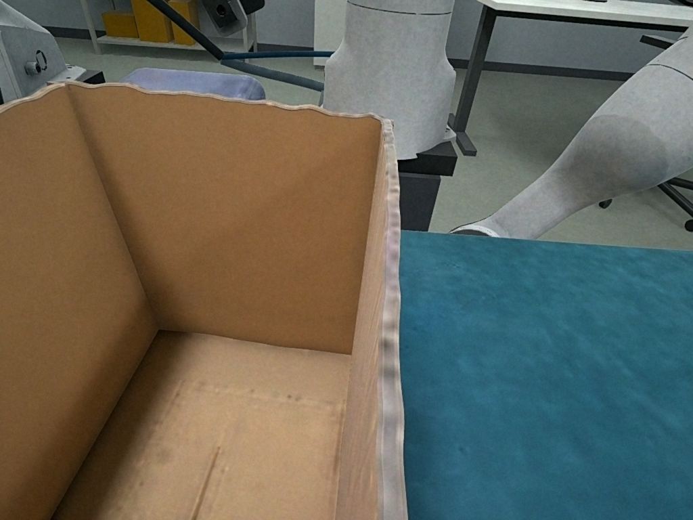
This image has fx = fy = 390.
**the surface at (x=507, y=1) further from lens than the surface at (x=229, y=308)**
yep

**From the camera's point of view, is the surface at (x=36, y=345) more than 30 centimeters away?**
nope

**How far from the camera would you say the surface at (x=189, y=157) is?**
17 centimeters

